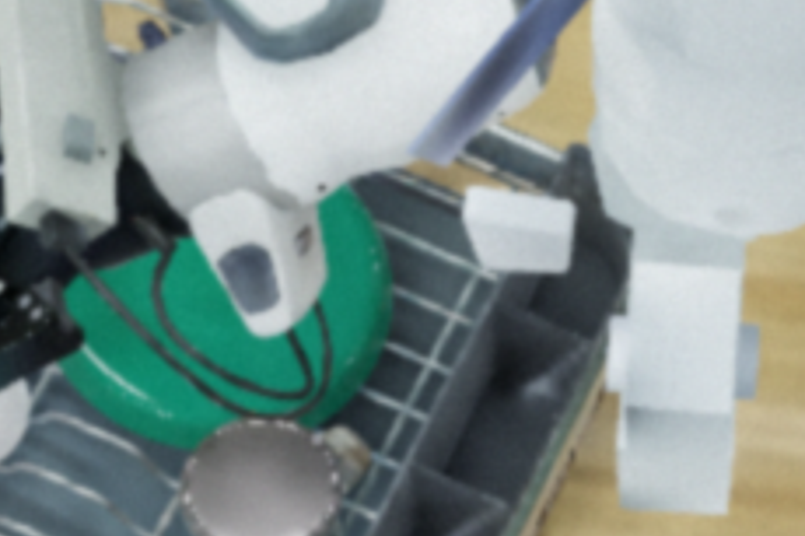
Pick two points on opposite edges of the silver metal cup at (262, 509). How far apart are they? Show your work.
Real size ≈ 7.4 cm
Edges: (182, 509), (339, 509)
Size in pixels = 339 − 182 = 157 px
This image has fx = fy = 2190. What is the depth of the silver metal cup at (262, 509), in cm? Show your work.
Depth = focal length × real size ÷ size in pixels = 2190 × 7.4 ÷ 157 = 103.2 cm
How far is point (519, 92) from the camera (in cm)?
89.9
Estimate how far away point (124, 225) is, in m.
0.94
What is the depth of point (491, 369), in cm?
115.5
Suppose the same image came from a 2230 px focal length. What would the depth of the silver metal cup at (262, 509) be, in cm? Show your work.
Depth = focal length × real size ÷ size in pixels = 2230 × 7.4 ÷ 157 = 105.1 cm
